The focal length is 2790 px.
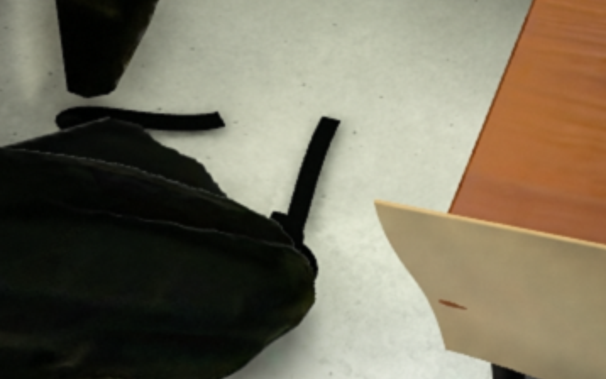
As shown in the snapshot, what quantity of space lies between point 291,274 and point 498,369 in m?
0.751

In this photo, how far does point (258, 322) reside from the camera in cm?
274.7

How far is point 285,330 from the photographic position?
9.034 ft

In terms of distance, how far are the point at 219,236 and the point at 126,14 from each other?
316 millimetres

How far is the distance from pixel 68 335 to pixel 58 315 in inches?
0.99

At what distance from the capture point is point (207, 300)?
8.999 ft

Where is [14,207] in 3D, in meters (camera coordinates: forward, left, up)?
(2.838, 0.293, -0.018)

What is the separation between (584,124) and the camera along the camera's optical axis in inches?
79.13

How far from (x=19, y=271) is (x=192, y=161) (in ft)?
0.795

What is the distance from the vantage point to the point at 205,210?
111.19 inches

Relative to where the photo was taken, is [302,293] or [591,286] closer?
[591,286]

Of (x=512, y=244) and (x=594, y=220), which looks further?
(x=594, y=220)

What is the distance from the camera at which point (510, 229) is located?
176.0 cm

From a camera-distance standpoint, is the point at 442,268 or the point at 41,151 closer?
the point at 442,268

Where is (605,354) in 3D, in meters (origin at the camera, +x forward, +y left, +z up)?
(1.902, -0.206, -0.113)

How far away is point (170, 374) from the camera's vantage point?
2.722 m

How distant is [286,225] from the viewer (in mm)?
2842
